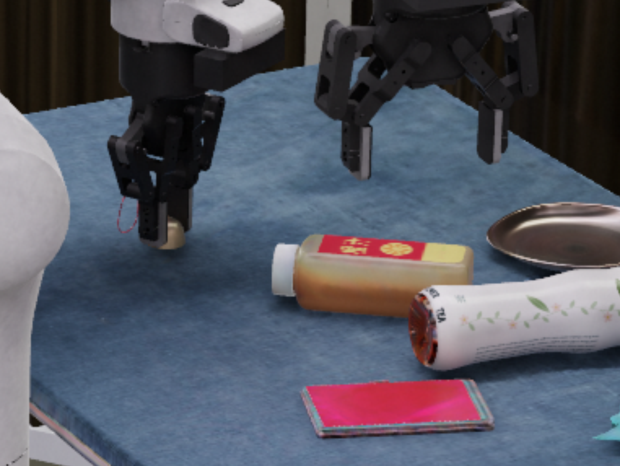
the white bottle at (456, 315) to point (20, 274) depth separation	2.1 ft.
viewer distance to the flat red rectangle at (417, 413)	11.9 ft.
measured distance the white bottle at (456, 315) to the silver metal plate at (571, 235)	1.0 ft.
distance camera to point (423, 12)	10.5 ft.
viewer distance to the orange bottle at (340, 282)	12.5 ft.
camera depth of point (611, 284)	12.3 ft.
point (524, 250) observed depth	12.9 ft.
